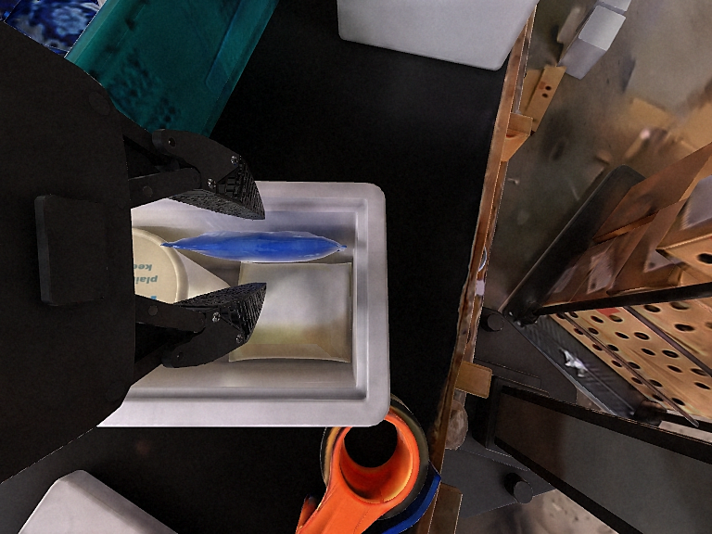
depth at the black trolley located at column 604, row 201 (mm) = 1129
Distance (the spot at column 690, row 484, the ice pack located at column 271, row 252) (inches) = 20
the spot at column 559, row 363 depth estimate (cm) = 96
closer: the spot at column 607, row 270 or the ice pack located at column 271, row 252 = ice pack located at column 271, row 252
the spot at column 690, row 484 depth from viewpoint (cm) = 31
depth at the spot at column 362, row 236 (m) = 0.20
